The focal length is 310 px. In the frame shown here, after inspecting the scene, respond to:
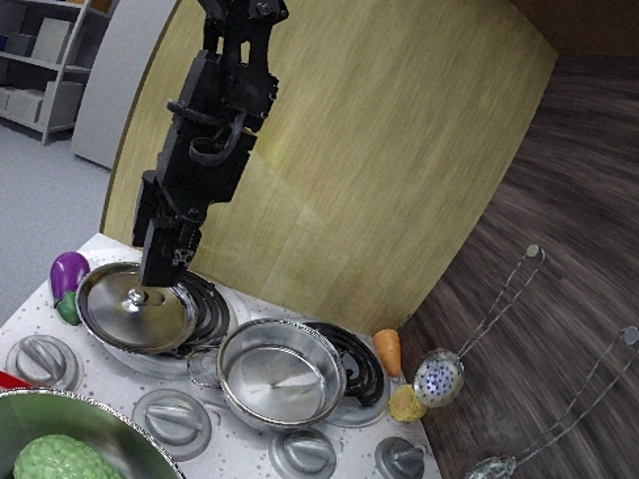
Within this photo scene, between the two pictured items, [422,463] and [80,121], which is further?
[80,121]

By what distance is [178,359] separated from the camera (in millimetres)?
191

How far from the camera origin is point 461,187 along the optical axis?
306mm

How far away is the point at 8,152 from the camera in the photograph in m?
1.061

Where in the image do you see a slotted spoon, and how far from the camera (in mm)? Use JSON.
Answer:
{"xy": [439, 391], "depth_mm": 222}

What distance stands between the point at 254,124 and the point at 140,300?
144 mm

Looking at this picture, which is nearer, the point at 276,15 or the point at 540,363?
the point at 276,15

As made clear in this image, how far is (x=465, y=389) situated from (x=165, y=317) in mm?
273

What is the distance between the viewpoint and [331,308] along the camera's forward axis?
34.8 cm

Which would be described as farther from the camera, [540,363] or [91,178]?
[91,178]

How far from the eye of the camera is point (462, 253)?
0.331m

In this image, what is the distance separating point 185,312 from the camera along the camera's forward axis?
22.3 centimetres

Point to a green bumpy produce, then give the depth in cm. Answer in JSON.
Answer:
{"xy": [50, 470], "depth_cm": 5.2}

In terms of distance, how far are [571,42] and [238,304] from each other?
1.558 feet

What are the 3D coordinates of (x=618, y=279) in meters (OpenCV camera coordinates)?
(0.224, 0.027, 0.150)

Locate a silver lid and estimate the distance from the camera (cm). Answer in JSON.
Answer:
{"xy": [110, 322], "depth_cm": 17.1}

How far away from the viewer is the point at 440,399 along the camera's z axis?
21.6 centimetres

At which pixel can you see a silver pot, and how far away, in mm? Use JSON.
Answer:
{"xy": [283, 354], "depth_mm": 250}

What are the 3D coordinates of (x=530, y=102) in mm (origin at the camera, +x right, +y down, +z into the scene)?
(247, -156, 272)

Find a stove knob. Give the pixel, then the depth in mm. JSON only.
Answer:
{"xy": [37, 355], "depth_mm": 116}

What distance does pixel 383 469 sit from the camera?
19.5 centimetres

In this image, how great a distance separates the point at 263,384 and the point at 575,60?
18.29 inches
